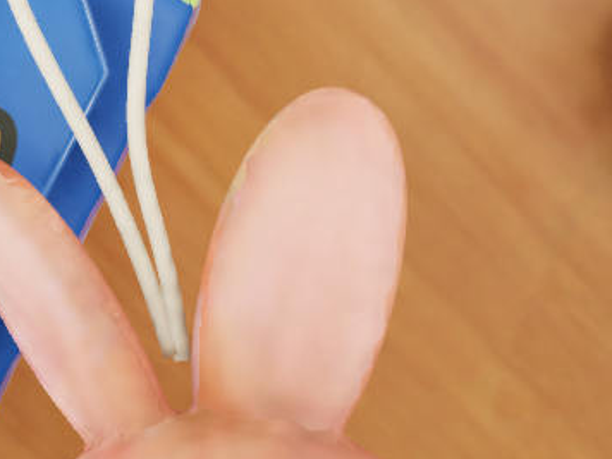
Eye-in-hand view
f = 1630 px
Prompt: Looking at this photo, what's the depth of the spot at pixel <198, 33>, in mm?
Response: 259 millimeters.

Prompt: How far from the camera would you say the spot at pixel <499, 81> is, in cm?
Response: Around 26.6 centimeters.

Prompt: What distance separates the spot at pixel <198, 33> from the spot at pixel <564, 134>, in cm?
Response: That's roughly 6.2 centimeters.

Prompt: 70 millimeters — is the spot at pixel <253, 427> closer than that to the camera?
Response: no

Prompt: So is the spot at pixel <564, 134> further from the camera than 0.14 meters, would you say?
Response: yes

